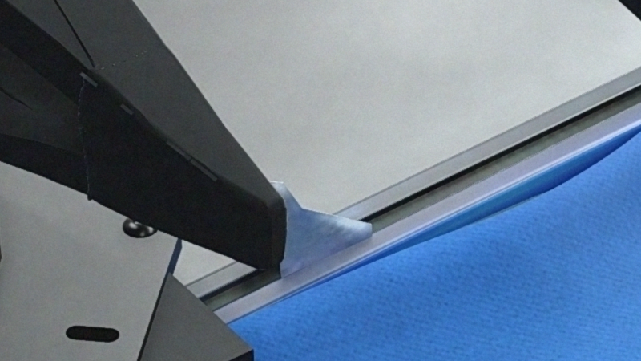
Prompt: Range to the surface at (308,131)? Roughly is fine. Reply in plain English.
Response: I'd say 99 cm.

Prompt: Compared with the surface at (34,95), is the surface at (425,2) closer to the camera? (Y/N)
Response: N

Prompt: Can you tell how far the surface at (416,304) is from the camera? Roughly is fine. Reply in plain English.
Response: It's about 91 cm away.

